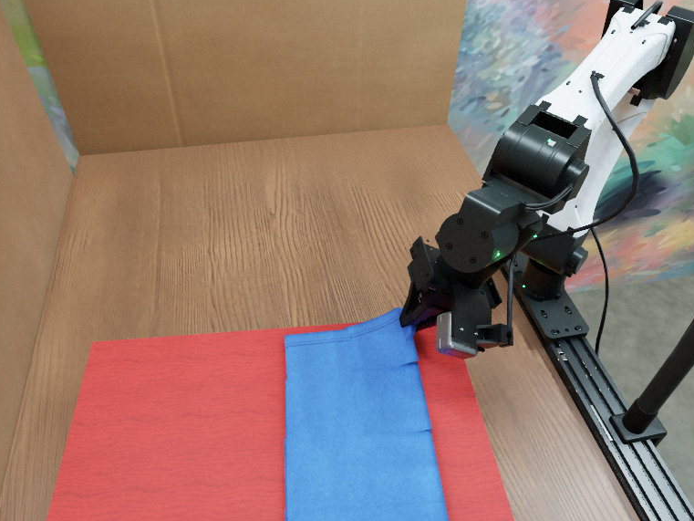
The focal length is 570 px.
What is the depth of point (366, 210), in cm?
107.1
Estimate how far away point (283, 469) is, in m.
0.596
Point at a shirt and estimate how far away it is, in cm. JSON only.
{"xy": [367, 455], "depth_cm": 60.1}
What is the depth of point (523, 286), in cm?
88.4
